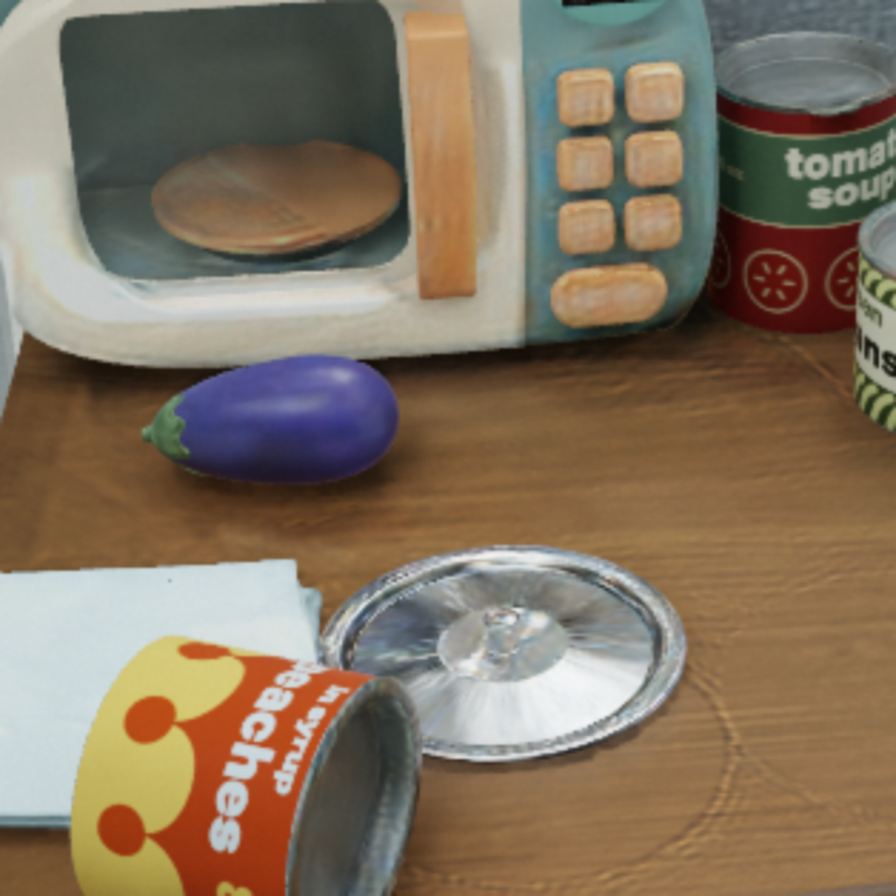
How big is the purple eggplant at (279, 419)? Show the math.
True size ≈ 7.3 cm
Edge pixels: (154, 419), (399, 419)
Size in pixels = 399 - 154 = 245 px
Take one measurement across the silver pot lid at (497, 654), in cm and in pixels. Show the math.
True size ≈ 10.0 cm
Edge pixels: (316, 654), (686, 654)
Size in pixels = 686 - 316 = 370 px
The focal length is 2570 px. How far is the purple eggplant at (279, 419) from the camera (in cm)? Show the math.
Distance from the camera = focal length * true size / size in pixels = 2570 * 7.3 / 245 = 76.6 cm
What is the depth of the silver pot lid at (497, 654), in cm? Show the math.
Distance from the camera = focal length * true size / size in pixels = 2570 * 10.0 / 370 = 69.5 cm
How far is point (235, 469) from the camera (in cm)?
76.3
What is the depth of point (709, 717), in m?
0.680
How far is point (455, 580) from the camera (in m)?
0.733
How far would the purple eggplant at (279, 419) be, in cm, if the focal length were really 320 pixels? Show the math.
Distance from the camera = focal length * true size / size in pixels = 320 * 7.3 / 245 = 9.5 cm
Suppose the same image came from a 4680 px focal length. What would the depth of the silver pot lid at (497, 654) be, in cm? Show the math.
Distance from the camera = focal length * true size / size in pixels = 4680 * 10.0 / 370 = 126.5 cm
